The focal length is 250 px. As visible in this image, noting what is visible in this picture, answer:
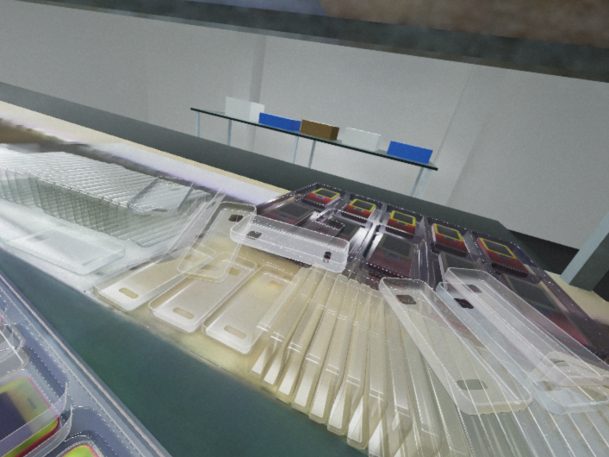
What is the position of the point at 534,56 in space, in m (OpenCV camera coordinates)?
(0.365, -0.274, 0.392)

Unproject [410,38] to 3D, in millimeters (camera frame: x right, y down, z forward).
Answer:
(188, -340, 438)

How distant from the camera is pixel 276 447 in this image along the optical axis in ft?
0.548

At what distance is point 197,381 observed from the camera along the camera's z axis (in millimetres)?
194

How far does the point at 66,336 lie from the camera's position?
20.4 cm

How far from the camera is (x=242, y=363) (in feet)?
0.704

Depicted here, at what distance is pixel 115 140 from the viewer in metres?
0.825

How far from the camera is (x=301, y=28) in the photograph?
492mm

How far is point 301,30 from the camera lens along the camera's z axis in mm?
493

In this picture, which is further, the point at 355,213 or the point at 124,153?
the point at 124,153

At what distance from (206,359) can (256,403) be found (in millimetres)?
56

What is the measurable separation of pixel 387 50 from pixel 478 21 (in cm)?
15.4

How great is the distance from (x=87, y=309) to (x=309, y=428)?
22.3 cm

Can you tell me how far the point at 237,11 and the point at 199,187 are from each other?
15.19 inches

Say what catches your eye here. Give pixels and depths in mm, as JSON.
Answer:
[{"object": "clear case", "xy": [62, 250], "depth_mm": 291}]

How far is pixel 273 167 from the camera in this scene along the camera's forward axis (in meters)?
0.947

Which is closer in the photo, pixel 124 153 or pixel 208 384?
pixel 208 384

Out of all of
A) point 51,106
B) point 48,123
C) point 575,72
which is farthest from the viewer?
point 51,106
